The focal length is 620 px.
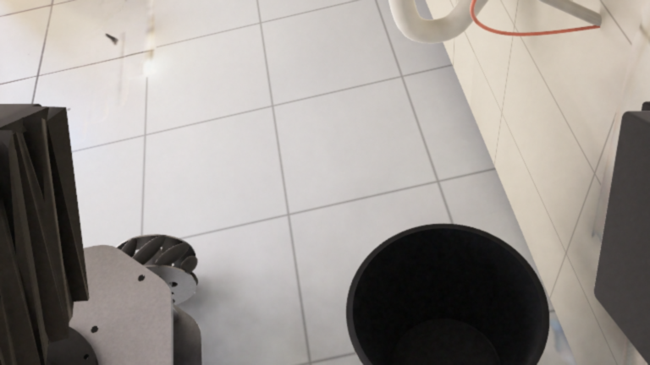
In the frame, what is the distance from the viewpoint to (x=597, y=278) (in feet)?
0.28

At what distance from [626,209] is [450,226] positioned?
0.99 metres

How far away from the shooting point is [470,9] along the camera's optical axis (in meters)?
0.66

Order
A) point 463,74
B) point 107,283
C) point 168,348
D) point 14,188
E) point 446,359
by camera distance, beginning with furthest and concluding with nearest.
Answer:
1. point 463,74
2. point 446,359
3. point 107,283
4. point 168,348
5. point 14,188

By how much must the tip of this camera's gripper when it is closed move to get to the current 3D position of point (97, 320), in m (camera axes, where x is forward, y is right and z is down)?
(0.933, -0.377, 0.225)

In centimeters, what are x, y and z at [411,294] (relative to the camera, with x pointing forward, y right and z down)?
(117.4, 16.5, 21.4)

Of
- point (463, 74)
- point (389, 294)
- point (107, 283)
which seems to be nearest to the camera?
point (107, 283)

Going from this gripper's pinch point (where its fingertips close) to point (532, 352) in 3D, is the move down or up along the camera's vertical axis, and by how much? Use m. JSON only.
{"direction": "down", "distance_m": 0.251}

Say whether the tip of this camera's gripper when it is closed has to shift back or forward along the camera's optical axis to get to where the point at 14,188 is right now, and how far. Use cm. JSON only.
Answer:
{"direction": "back", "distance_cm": 1.8}

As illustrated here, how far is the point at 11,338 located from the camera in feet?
0.22

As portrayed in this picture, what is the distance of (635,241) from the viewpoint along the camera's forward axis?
2.96 inches

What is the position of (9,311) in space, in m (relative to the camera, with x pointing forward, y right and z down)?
(0.067, -0.034, 0.014)

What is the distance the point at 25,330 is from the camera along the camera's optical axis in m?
0.07

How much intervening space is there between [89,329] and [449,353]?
669 mm

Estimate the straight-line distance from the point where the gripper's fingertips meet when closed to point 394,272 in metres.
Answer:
1.04

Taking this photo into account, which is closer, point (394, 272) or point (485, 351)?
point (394, 272)

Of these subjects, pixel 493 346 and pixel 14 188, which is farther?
pixel 493 346

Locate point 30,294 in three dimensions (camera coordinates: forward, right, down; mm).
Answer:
(70, -34, 13)

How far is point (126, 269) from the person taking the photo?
106.8cm

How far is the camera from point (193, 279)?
1.28 meters

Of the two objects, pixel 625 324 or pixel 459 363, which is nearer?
pixel 625 324

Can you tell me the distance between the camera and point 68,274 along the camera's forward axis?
8.3 cm

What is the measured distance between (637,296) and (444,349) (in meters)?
1.20

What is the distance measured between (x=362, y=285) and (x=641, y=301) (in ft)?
3.19

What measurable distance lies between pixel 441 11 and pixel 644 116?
5.582ft

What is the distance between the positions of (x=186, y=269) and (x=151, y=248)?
0.268 feet

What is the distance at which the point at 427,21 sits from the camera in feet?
3.54
